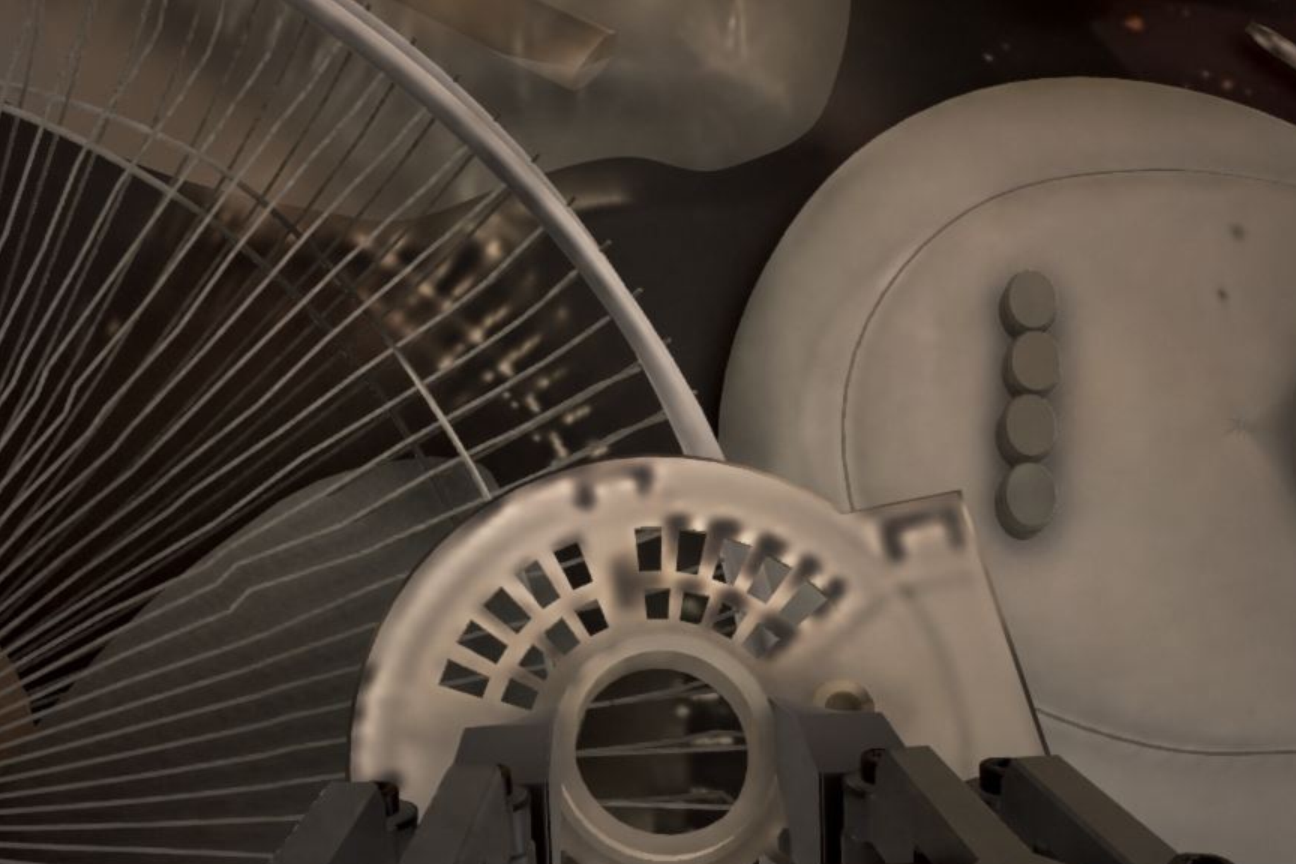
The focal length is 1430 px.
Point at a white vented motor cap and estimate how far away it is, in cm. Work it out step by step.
Location: (891, 596)
Endpoints: (358, 673), (1015, 650)
Apparent size = √((1015 − 358)² + (673 − 650)²) = 657 px
Actual size ≈ 11.0 cm
Depth = focal length × actual size / apparent size = 1430 × 11.0 / 657 = 23.9 cm
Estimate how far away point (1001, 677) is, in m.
0.238
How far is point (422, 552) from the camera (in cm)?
33.7
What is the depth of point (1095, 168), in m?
0.384
